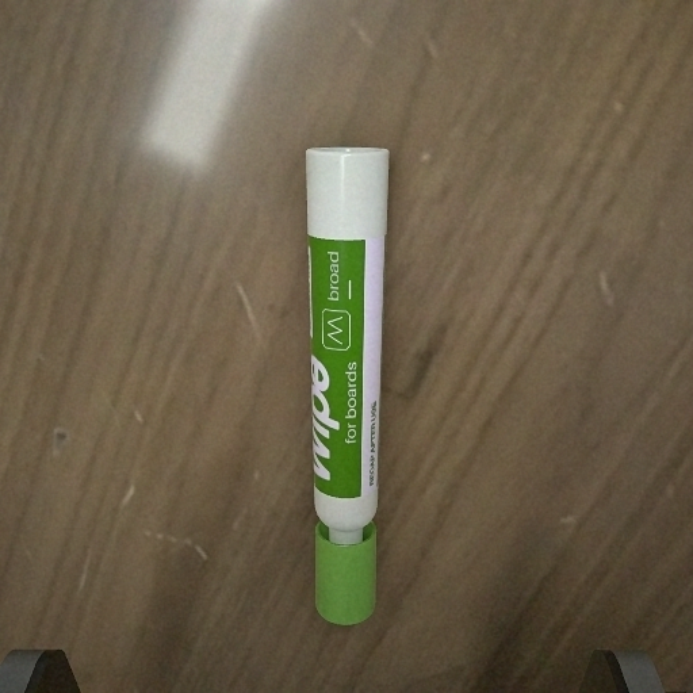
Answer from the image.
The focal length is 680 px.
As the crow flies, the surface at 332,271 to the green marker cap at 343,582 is 3 inches.
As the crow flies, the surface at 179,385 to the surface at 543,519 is 4 inches.
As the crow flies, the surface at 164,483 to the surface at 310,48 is 5 inches.
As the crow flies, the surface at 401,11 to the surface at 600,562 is 6 inches.
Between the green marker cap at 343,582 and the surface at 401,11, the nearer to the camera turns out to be the surface at 401,11.
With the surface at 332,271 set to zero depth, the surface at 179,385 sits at 1 inch.
